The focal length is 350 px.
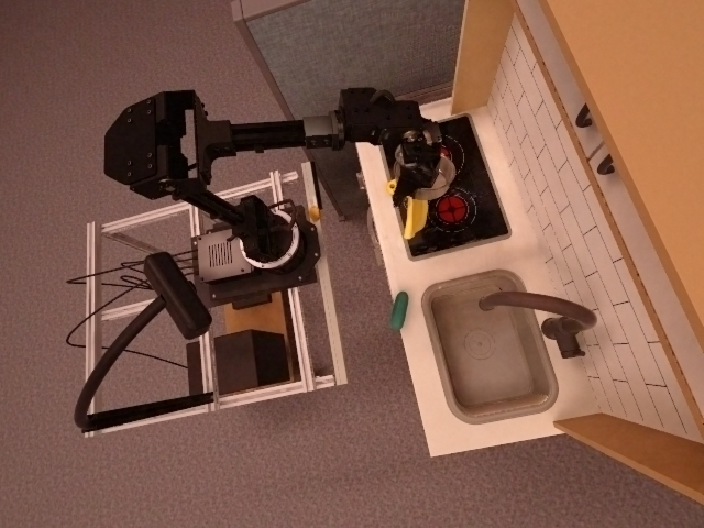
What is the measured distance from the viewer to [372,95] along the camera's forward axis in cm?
37.3

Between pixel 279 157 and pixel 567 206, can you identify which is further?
pixel 279 157

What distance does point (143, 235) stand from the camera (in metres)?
1.55

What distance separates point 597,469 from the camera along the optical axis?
106.6cm

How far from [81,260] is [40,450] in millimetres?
774

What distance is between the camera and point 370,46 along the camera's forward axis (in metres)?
0.68

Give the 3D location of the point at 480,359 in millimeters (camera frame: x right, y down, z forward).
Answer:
(241, 179, 662)

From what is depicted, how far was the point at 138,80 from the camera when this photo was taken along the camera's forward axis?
1786 mm

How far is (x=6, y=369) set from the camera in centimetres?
149.9

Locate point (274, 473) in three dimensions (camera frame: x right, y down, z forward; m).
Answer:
(-0.268, 0.725, 1.217)

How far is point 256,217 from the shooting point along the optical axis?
1.936 feet

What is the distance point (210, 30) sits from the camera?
1.79 meters

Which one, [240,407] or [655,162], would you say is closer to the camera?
[655,162]

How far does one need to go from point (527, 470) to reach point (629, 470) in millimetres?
289

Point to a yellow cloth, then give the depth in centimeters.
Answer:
(420, 211), 62.9 centimeters

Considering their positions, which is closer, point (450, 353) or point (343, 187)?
point (450, 353)

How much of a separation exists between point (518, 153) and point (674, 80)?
417 millimetres

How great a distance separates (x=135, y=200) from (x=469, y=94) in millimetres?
1525

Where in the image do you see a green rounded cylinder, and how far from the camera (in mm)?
(398, 312), 622 mm
